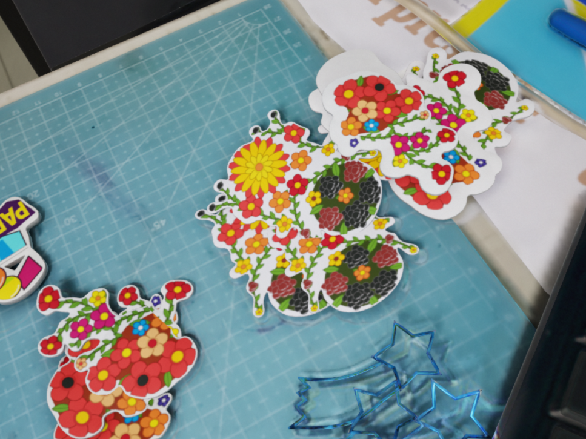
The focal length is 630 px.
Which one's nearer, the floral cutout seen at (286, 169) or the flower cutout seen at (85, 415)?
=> flower cutout
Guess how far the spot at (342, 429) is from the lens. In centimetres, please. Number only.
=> 19.4
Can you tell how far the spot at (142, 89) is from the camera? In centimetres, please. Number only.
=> 27.8
